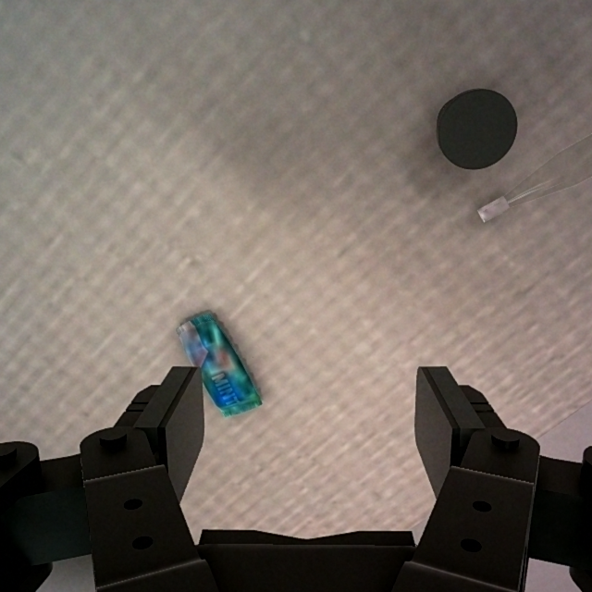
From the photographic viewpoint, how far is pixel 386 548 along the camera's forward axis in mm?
83

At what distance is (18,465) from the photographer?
0.339 feet

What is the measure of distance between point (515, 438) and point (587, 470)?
0.041 ft

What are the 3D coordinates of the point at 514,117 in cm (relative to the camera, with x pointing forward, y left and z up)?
(22.8, -8.3, 6.8)

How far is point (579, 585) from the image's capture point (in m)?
0.107

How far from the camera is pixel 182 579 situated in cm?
6.5

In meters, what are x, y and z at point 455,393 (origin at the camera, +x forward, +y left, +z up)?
(0.133, -0.036, -0.022)

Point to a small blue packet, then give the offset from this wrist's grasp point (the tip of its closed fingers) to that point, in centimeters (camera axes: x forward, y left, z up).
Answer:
(221, 384), offset (14.5, 4.1, -1.6)

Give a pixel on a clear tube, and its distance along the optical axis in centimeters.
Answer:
(562, 167), 24.9 centimeters

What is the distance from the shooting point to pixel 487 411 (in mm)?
134

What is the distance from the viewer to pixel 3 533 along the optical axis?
0.104 metres

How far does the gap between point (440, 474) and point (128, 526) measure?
72 mm

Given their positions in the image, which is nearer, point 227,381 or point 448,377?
point 448,377

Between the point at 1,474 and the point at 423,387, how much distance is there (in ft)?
0.304

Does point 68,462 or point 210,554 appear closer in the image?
point 210,554

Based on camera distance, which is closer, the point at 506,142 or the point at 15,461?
the point at 15,461

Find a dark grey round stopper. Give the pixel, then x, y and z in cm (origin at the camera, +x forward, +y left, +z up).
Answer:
(493, 129), at (23.0, -7.6, 6.4)

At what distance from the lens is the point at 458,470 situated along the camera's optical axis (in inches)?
3.59

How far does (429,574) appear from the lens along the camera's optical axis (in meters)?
0.066

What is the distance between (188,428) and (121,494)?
0.177ft
